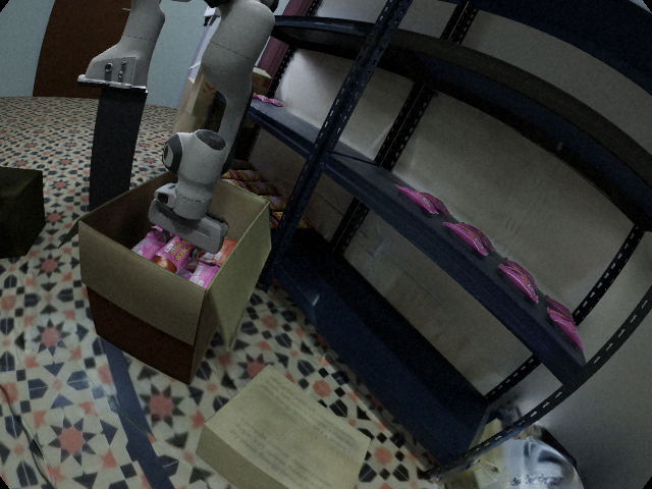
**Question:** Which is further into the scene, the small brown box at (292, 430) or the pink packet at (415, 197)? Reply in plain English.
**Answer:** Given the small brown box at (292, 430) and the pink packet at (415, 197), the farther one from the lens is the pink packet.

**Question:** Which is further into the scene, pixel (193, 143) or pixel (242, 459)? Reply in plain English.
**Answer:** Given pixel (193, 143) and pixel (242, 459), the farther one from the lens is pixel (193, 143).

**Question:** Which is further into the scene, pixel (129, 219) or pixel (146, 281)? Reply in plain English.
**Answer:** Given pixel (129, 219) and pixel (146, 281), the farther one from the lens is pixel (129, 219).

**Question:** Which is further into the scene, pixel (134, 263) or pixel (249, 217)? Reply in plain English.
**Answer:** Given pixel (134, 263) and pixel (249, 217), the farther one from the lens is pixel (249, 217).

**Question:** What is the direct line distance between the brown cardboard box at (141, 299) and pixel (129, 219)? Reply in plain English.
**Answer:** Measured point to point, the brown cardboard box at (141, 299) and pixel (129, 219) are 10.1 inches apart.

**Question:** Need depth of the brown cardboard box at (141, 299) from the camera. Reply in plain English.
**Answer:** The distance from the camera to the brown cardboard box at (141, 299) is 17.2 inches.

